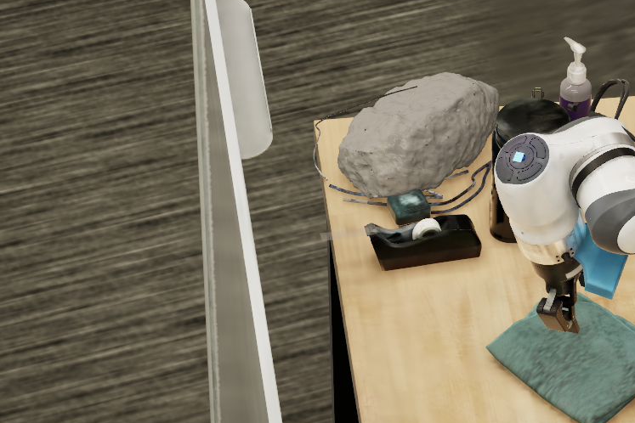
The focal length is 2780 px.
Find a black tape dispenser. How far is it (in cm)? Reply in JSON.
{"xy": [443, 247], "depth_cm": 392.9}
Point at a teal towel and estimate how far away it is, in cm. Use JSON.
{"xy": [620, 358], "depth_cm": 374.5}
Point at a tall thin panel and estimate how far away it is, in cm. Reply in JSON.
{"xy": [252, 409], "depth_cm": 342.2}
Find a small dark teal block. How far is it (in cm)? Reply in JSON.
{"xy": [405, 210], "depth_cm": 399.8}
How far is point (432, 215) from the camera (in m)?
4.032
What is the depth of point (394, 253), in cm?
391.4
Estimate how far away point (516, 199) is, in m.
3.331
